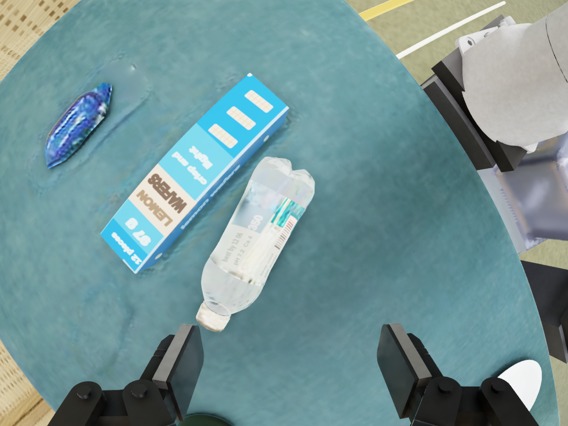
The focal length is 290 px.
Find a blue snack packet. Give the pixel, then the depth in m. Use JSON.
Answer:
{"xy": [84, 113], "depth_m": 0.256}

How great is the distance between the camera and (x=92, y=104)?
0.843 feet

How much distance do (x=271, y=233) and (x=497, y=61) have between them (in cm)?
30.8

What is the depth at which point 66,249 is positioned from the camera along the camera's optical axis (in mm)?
282

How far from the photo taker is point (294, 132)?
0.298 meters

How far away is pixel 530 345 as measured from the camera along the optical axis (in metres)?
0.332

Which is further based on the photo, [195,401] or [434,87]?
[434,87]

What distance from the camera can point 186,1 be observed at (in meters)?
0.286

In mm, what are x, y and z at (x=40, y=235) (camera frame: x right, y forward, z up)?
(-308, 278, -28)

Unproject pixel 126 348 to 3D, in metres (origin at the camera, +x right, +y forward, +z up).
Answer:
(-0.189, 0.289, -0.162)

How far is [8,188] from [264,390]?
0.432 m

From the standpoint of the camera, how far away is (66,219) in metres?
0.281

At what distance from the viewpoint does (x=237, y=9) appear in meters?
0.291

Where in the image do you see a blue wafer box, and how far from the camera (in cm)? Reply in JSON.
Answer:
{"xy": [246, 113], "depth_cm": 24.7}

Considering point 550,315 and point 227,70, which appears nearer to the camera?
point 227,70

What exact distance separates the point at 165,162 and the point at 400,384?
23.9 cm

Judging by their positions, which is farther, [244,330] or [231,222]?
[244,330]

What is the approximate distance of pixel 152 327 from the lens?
291 mm

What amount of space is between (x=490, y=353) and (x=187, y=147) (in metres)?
0.483

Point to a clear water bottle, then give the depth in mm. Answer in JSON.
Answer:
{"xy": [282, 204], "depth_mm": 241}
